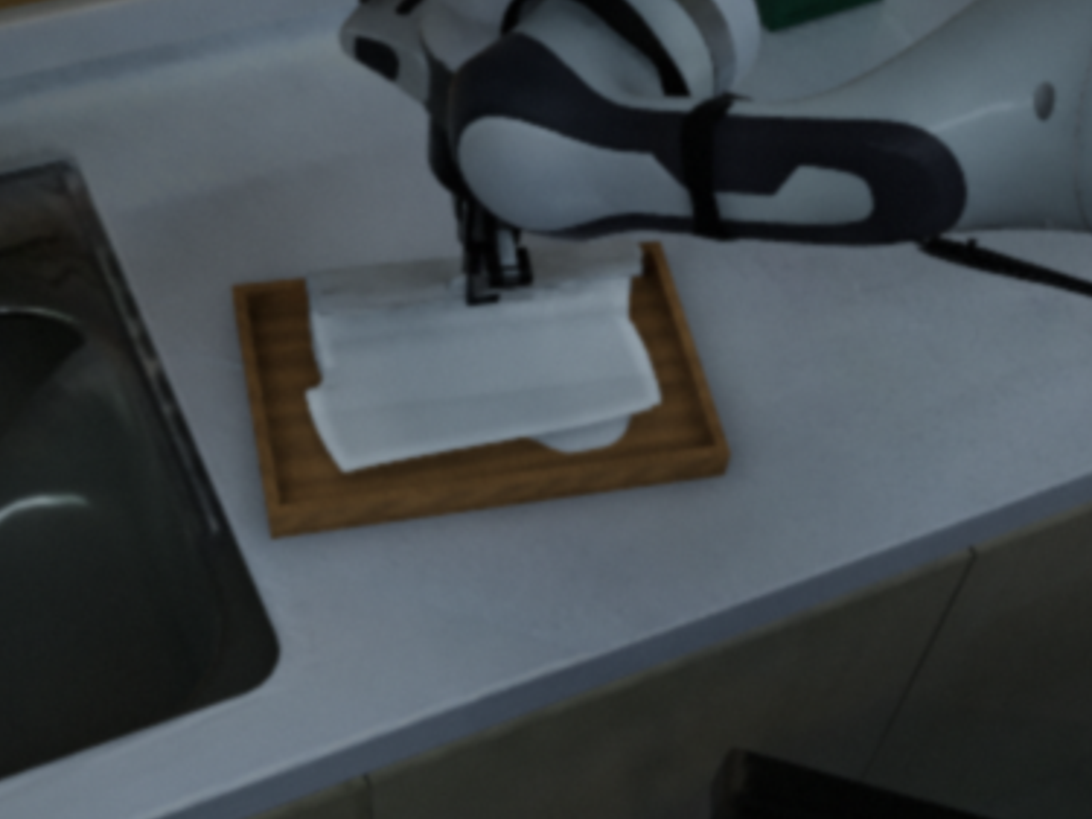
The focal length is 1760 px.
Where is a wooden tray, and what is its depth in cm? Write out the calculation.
Location: (403, 502)
Edges: (268, 519), (730, 456)
Apparent span = sqrt((730 - 268)**2 + (519 - 456)**2) = 466 px
Real span ~ 30.0 cm
Depth = focal length * real span / apparent span = 1760 * 30.0 / 466 = 113.3 cm
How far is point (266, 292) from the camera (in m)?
1.186
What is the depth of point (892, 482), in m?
1.197
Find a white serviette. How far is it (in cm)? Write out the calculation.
Location: (580, 371)
Edges: (320, 373), (641, 341)
Apparent span = sqrt((641 - 320)**2 + (373 - 341)**2) = 323 px
Real span ~ 21.6 cm
Depth = focal length * real span / apparent span = 1760 * 21.6 / 323 = 117.7 cm
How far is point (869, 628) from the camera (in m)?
1.305
